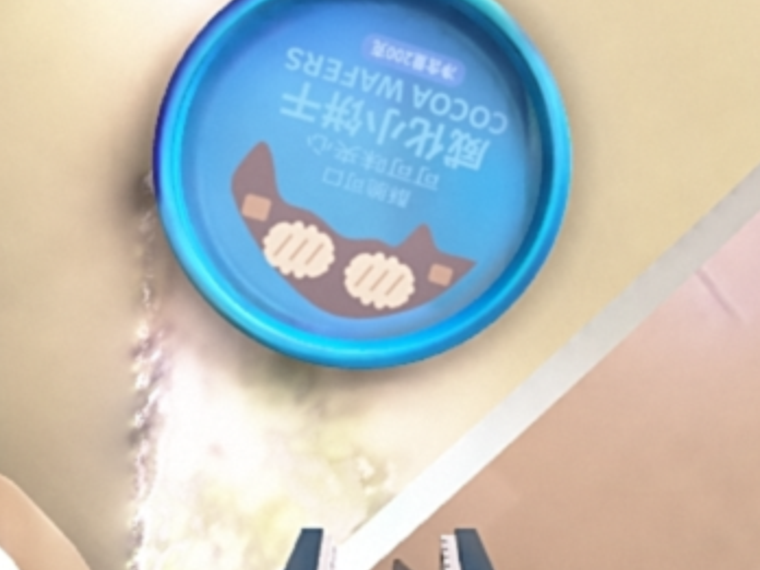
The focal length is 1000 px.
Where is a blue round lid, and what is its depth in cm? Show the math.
Position in the image: (374, 103)
Opposite edges: (214, 309), (508, 15)
Apparent size = √((508 - 214)² + (309 - 15)²) = 416 px
True size ≈ 11.4 cm
Distance from the camera = focal length × true size / apparent size = 1000 × 11.4 / 416 = 27.4 cm
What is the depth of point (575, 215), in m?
0.286
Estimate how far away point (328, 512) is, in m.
0.306
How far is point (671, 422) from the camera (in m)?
1.142
